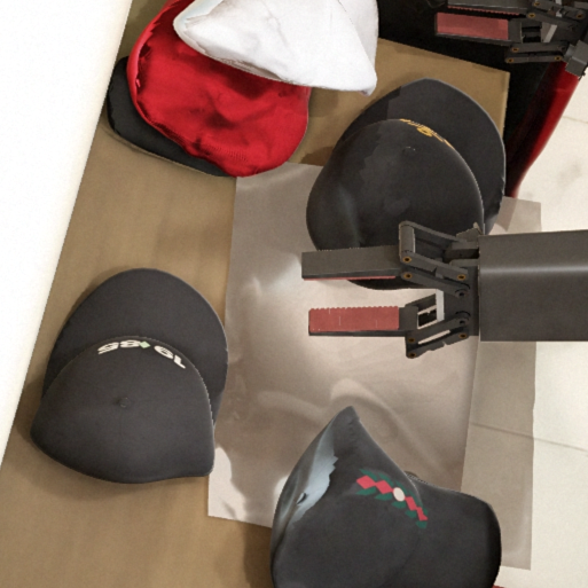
The actual distance between the black cap located at (158,383) and the white cap located at (297,23) is close to 0.39 m.
distance from the point at (208,363) to the point at (123,244) is roughly 0.16 m
Looking through the camera, the black cap located at (158,383) is about 1.61 m away.
